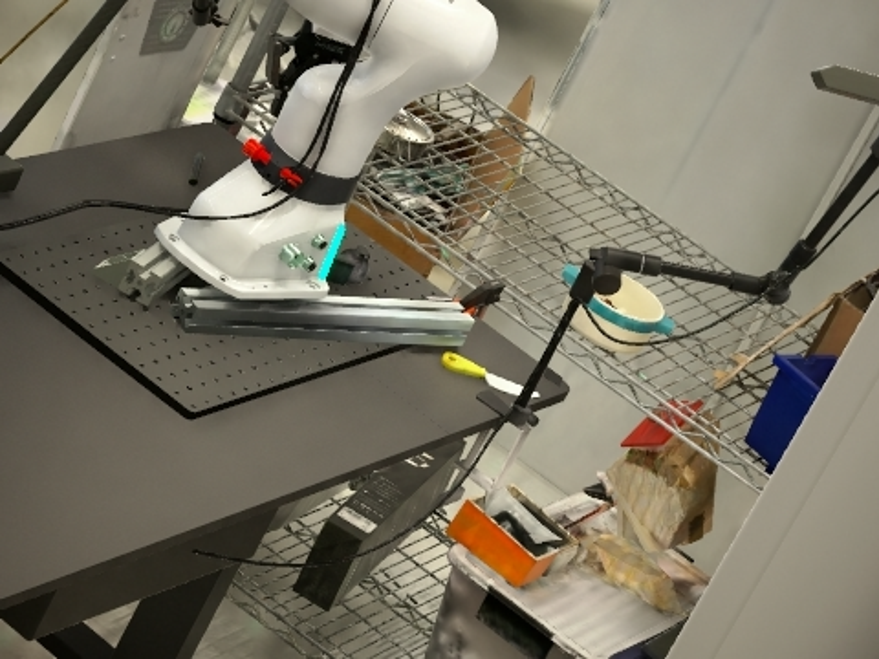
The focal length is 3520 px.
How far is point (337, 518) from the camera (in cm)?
483.4
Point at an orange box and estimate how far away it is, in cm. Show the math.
Pixel: (502, 544)
Edges: (467, 498), (547, 568)
Size in pixels = √((547 − 467)² + (568 − 498)²) = 106 px
Physical size ≈ 14.7 cm
Distance = focal length × physical size / size in pixels = 3520 × 14.7 / 106 = 488.2 cm
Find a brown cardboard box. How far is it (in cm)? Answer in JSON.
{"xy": [850, 308], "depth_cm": 450.0}
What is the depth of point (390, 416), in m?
4.003
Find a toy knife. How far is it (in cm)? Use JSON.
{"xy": [455, 363], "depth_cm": 417.4}
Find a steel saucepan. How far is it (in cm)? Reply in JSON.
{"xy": [390, 145], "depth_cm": 475.4}
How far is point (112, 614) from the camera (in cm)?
487.3
